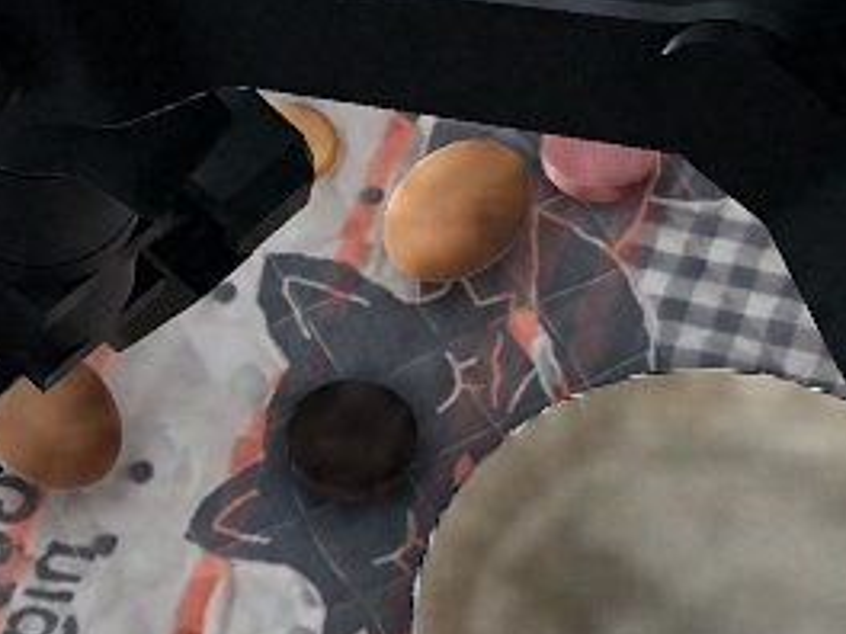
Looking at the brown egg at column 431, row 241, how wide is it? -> 5.0 cm
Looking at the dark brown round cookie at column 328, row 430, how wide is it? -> 4.5 cm
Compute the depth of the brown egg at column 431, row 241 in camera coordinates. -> 72.3 cm
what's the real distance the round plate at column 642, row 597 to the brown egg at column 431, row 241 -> 14.5 cm
